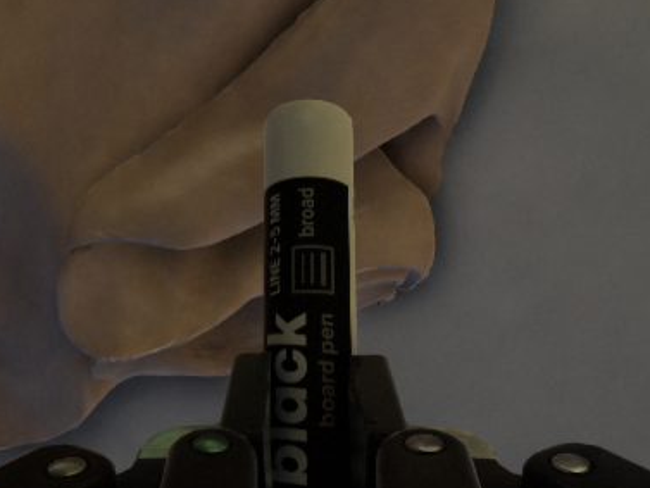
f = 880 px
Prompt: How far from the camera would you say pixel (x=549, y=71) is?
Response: The camera sees pixel (x=549, y=71) at a depth of 27.6 centimetres.

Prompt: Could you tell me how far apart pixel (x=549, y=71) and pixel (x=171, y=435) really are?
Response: The direct distance between pixel (x=549, y=71) and pixel (x=171, y=435) works out to 19.0 centimetres.

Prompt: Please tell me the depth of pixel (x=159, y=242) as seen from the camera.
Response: Pixel (x=159, y=242) sits 23.5 centimetres from the camera.

